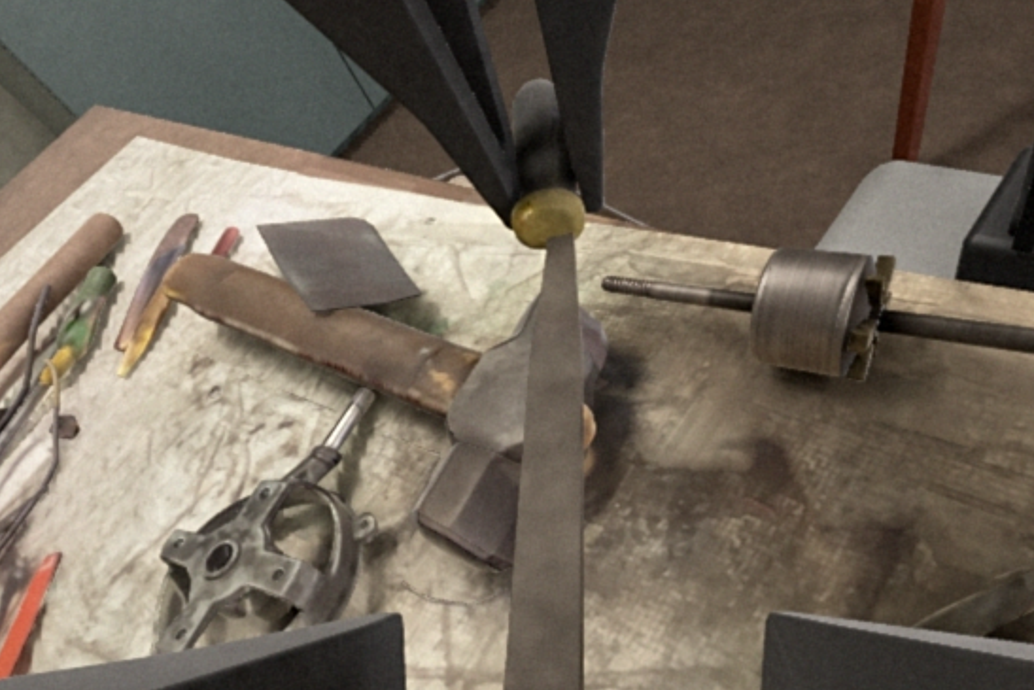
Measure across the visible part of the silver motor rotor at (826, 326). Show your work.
True size ≈ 4.1 cm
Endpoints: (823, 374), (833, 251)
Size in the image = √((833 − 823)² + (374 − 251)²) = 123 px
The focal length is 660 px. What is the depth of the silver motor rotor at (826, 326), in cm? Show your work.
Distance = focal length × true size ÷ size in the image = 660 × 4.1 ÷ 123 = 22.0 cm
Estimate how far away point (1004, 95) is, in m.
0.980
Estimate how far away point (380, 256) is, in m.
0.366
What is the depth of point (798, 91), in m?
1.140
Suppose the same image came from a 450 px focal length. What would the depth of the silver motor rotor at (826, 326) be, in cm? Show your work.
Distance = focal length × true size ÷ size in the image = 450 × 4.1 ÷ 123 = 15.0 cm
